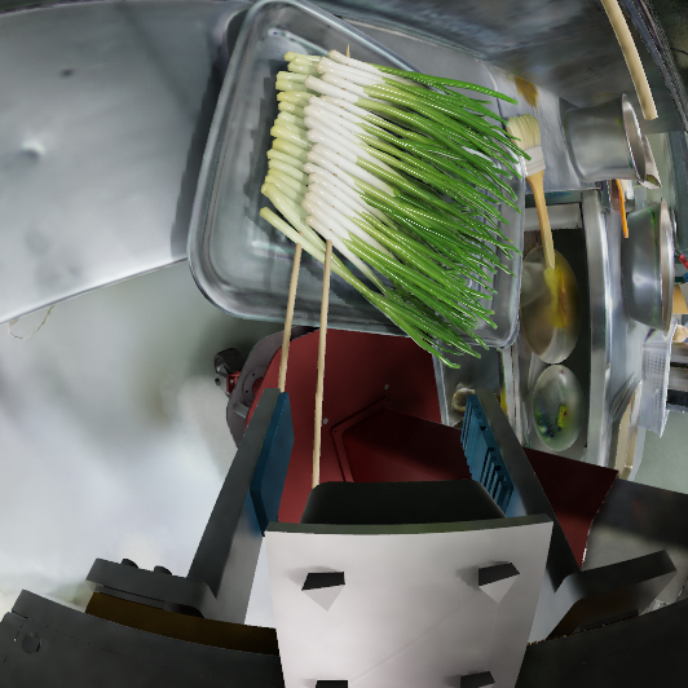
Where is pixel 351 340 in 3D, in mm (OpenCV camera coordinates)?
(15, -7, 835)

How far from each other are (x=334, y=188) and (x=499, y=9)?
0.220 meters

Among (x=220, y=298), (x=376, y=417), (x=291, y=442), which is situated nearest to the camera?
(x=291, y=442)

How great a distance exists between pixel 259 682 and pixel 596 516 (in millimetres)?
553

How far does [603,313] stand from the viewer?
66.5 cm

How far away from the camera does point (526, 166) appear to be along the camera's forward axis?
38.0 cm

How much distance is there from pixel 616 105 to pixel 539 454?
0.549m

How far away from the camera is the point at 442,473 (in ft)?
2.033

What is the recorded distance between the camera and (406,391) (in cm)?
95.5

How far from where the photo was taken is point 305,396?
2.553ft

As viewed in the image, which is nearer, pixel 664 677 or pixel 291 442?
pixel 664 677

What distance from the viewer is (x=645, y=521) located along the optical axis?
386 mm

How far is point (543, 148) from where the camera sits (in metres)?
0.428

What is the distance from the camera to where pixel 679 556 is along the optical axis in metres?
0.321

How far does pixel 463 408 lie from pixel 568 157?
2.693 feet

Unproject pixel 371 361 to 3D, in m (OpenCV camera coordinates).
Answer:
(0.060, 0.038, 0.876)

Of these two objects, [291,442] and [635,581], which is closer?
[635,581]
